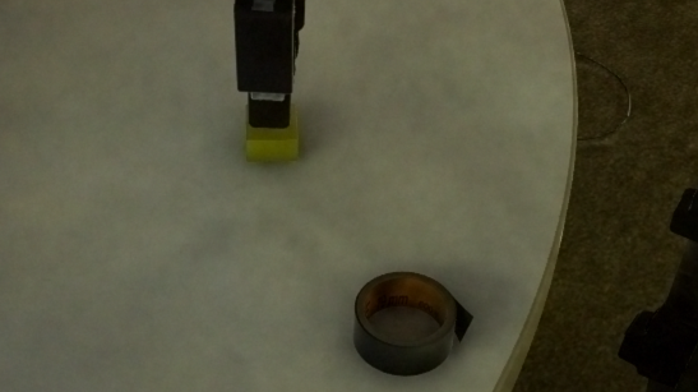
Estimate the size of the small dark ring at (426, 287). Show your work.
Actual span ≈ 5.2 cm
Edge pixels: (365, 284), (442, 361)
Span in the image = √((442 − 365)² + (361 − 284)²) = 109 px
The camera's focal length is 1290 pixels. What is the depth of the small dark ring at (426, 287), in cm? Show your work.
Depth = focal length × actual span ÷ span in the image = 1290 × 5.2 ÷ 109 = 61.5 cm
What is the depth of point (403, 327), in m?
0.628
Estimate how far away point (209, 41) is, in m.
0.803
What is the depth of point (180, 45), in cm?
79.8
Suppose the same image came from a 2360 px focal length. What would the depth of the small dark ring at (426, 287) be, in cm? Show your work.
Depth = focal length × actual span ÷ span in the image = 2360 × 5.2 ÷ 109 = 112.6 cm
